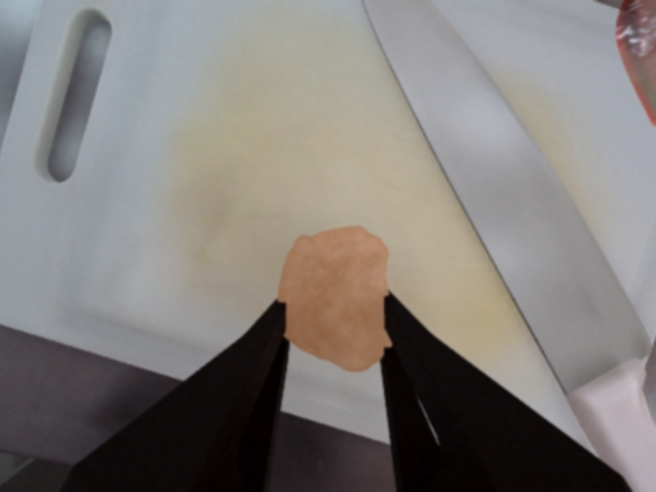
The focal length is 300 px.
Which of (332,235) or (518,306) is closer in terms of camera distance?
(332,235)

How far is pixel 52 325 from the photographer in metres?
0.156

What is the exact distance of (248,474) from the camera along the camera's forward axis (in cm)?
8.3

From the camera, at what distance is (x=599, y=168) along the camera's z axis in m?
0.150

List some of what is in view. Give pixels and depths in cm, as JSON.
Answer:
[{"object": "white handled kitchen knife", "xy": [607, 380], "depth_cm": 14.5}, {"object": "flat tan chicken", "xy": [338, 306], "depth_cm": 10.5}]

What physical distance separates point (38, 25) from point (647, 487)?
0.371 metres

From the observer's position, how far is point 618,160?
0.149 meters

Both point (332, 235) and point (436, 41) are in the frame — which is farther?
point (436, 41)

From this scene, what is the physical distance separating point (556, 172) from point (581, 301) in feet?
0.216

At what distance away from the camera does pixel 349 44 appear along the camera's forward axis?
0.148 m

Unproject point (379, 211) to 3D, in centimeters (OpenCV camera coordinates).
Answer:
(2.6, -1.8, 15.2)

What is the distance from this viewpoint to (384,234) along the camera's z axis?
0.500ft

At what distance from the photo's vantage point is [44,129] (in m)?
0.154

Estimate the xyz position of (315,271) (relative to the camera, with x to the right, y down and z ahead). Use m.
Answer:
(-0.004, 0.009, 0.103)

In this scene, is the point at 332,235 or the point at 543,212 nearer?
the point at 332,235

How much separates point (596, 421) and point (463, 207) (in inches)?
4.77

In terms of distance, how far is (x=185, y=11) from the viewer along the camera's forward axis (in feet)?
0.488

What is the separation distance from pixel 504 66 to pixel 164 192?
183 millimetres
